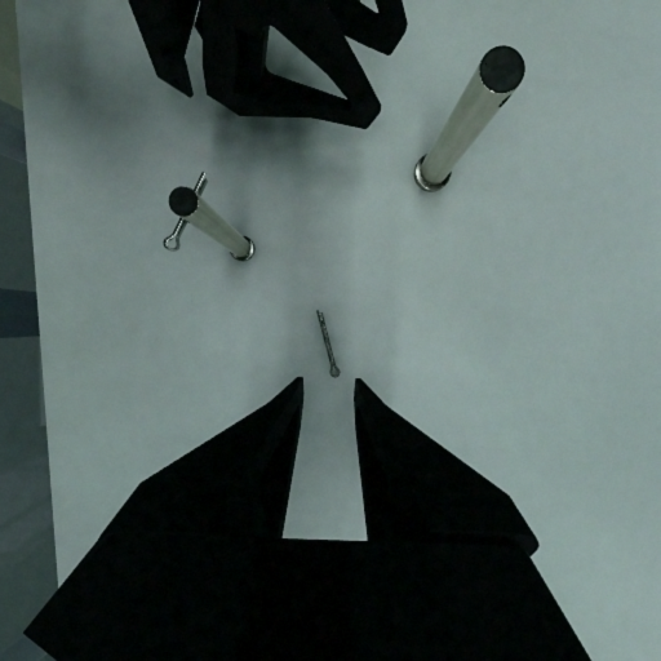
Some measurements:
The segment joining the wide silver metal pin near column 458, row 131 and pixel column 375, row 190 has a length of 5.6 cm.
The scene depth at the wide silver metal pin near column 458, row 131 is 11.0 cm.
In camera coordinates, the thin silver metal pin near column 203, row 213 has a depth of 9.8 cm.
